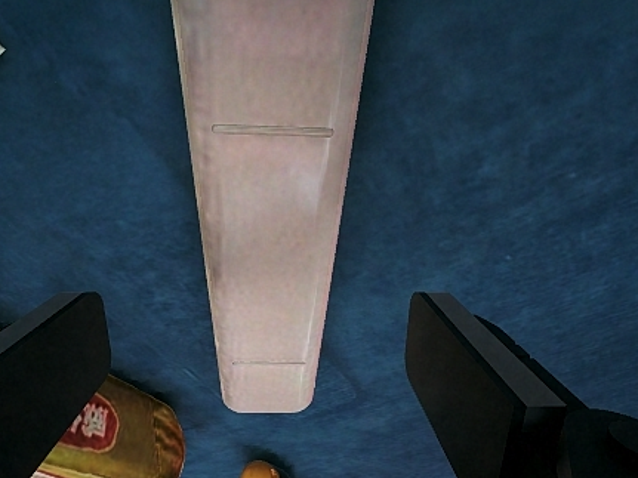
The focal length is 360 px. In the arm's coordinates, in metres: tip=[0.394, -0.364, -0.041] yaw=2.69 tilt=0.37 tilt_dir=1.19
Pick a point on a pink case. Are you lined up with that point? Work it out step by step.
Pink case: at (271, 271)
Going straight down, the gripper lands at: (262, 244)
Error right in the image ≈ 0.003 m
Error up in the image ≈ -0.012 m
Image right, in the arm's axes = (cos(yaw), sin(yaw)) = (cos(2.69), sin(2.69)) = (-0.900, 0.436)
Image up, in the arm's axes = (-sin(yaw), cos(yaw)) = (-0.436, -0.900)
Move = error right × image right + error up × image up = 0.003 × (-0.900, 0.436) + (-0.012) × (-0.436, -0.900) = (0.003, 0.012) m
Goal = tip + move = (0.394, -0.364) + (0.003, 0.012) = (0.397, -0.352) m
Length of the move = √(0.003² + 0.012²) = 0.012 m
Lined up (within 0.02 m)? 0.012 < 0.02, so yes
